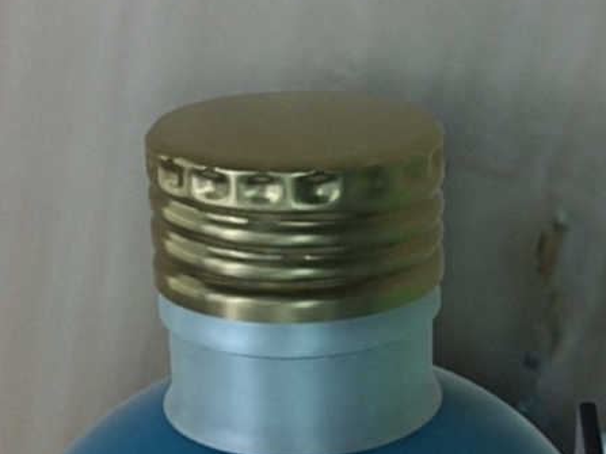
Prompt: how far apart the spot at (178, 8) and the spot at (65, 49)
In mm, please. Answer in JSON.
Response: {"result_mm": 17}

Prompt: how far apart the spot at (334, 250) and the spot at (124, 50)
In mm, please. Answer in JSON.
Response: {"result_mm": 63}

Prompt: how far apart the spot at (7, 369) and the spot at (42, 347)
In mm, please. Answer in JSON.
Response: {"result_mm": 7}

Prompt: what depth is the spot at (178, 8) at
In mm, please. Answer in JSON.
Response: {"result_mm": 179}

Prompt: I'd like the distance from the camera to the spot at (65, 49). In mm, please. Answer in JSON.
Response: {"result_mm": 187}

